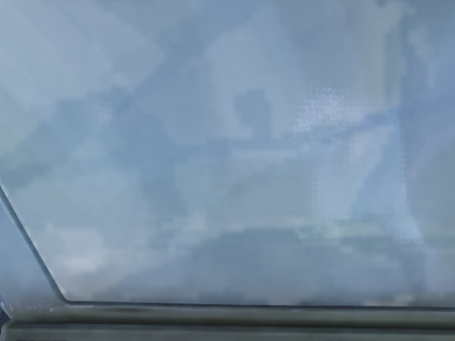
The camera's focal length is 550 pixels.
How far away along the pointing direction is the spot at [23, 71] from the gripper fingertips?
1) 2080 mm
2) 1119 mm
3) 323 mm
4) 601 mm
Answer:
3
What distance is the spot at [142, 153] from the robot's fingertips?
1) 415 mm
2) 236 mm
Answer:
1
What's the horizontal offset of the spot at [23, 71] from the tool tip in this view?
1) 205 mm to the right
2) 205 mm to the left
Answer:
2
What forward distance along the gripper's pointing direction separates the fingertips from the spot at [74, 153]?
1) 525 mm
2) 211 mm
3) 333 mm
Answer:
3
